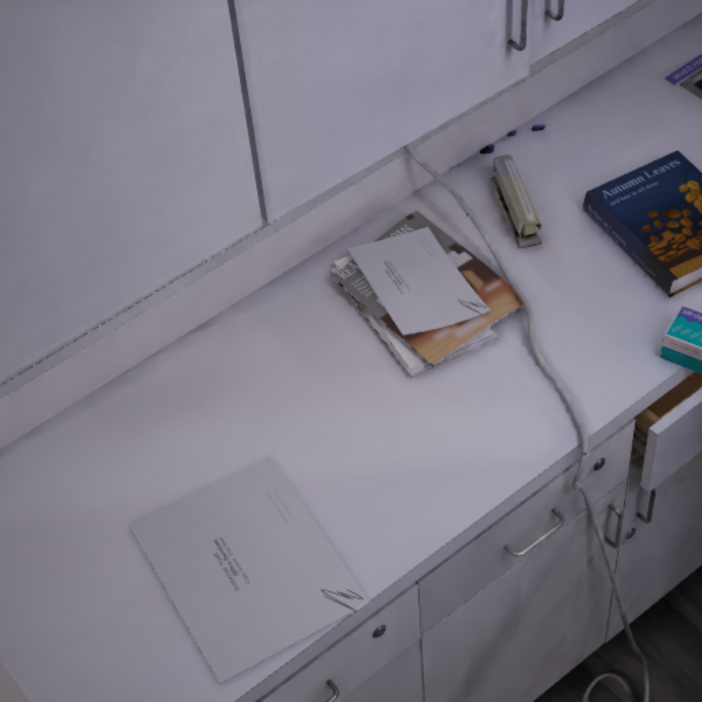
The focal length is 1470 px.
<question>Estimate depth: the hardcover book at pixel (x=647, y=199). [cm]</question>
<answer>247 centimetres</answer>
<question>Find which of the large envelope at pixel (x=254, y=605) and the stapler at pixel (x=505, y=192) lies farther from the camera.</question>
<answer>The stapler</answer>
<question>Which is the more faraway one, the surface at (x=81, y=697) or the surface at (x=438, y=676)?</question>
<answer>The surface at (x=438, y=676)</answer>
<question>distance between the hardcover book at pixel (x=647, y=199) and the magazine at pixel (x=505, y=302) (cm)?</question>
<answer>32 centimetres</answer>
<question>From the stapler at pixel (x=505, y=192), how far is the large envelope at pixel (x=254, y=605) (cm)?</question>
<answer>86 centimetres</answer>
<question>Tell me the distance between the camera and the magazine at pixel (x=505, y=302). [cm]</question>
<answer>238 centimetres</answer>
<question>Roughly how far is the surface at (x=628, y=403) from the surface at (x=243, y=624) in the actual scene (cm)?</question>
<answer>68 centimetres</answer>
<question>Could you estimate how far the surface at (x=628, y=403) is from the camera (cm)?</question>
<answer>226 centimetres</answer>
